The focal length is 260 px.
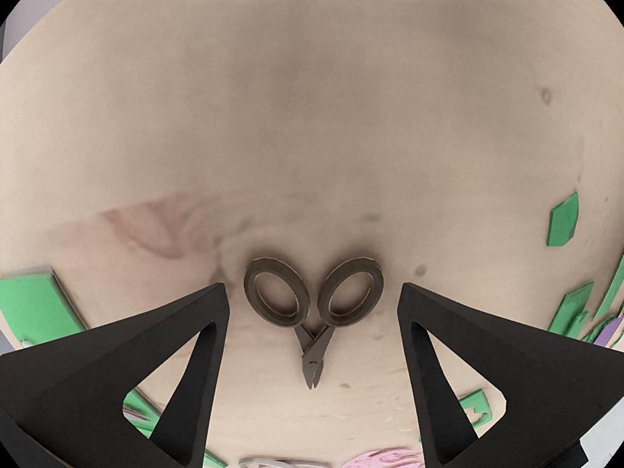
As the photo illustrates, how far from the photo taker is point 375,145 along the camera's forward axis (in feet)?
0.250

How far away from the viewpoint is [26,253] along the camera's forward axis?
0.093 metres

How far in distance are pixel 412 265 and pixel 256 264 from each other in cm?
5.9

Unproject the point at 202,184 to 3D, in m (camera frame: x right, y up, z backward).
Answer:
(-0.037, 0.017, -0.081)

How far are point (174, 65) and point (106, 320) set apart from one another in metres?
0.137

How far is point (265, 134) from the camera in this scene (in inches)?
2.94

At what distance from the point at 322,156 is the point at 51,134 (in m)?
0.123

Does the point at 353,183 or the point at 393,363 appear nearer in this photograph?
the point at 353,183

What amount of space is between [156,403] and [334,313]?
0.177 m

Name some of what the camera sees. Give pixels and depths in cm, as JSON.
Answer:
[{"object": "small dark scissors", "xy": [312, 358], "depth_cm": 10.8}, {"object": "thin grey-white ring", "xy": [242, 461], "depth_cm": 19.6}, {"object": "small green offcut", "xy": [566, 223], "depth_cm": 8.6}]

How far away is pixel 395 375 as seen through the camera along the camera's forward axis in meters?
0.126

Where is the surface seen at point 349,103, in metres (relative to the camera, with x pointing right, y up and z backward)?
(0.011, 0.040, -0.071)

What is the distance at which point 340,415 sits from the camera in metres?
0.146

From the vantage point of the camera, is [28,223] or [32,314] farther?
[32,314]

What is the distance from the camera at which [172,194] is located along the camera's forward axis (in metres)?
0.082

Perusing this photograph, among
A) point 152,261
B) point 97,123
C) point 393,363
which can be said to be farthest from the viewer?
point 393,363

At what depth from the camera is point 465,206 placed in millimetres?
85

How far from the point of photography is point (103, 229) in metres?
0.087
